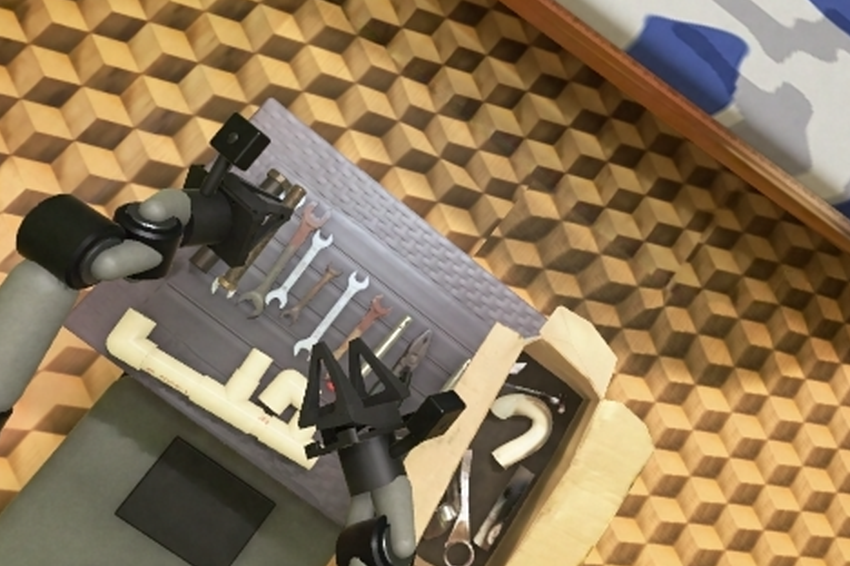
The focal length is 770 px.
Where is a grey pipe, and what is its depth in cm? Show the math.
Pixel: (489, 528)
Opposite edges: (479, 546), (527, 469)
Span in pixels = sqrt((527 - 479)^2 + (546 - 469)^2) = 91 px
Real span ≈ 11.9 cm
Distance from the camera = focal length * real span / span in pixels = 770 * 11.9 / 91 = 100.7 cm
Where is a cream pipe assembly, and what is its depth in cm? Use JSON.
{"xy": [246, 412], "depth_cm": 104.9}
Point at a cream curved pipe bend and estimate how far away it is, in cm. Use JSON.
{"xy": [538, 412], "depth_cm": 107.8}
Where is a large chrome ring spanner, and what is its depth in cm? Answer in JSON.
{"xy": [456, 532], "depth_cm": 105.2}
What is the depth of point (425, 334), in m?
1.154
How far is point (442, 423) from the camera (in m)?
0.693
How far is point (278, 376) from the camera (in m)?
1.075
